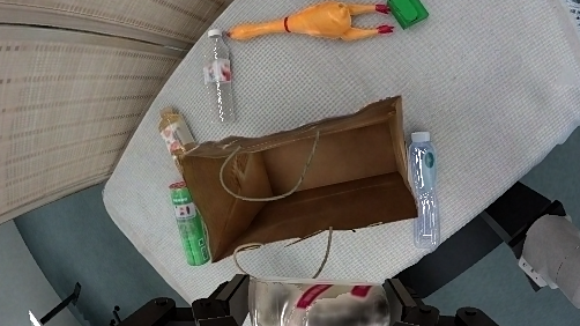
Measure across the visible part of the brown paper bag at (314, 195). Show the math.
True size: about 29.8 cm
Edge pixels: (203, 222), (411, 173)
Size in pixels = sqrt((411 - 203)^2 + (222 - 173)^2) = 214 px
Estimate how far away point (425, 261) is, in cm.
121.7
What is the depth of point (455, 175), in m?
0.534
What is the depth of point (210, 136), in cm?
58.5
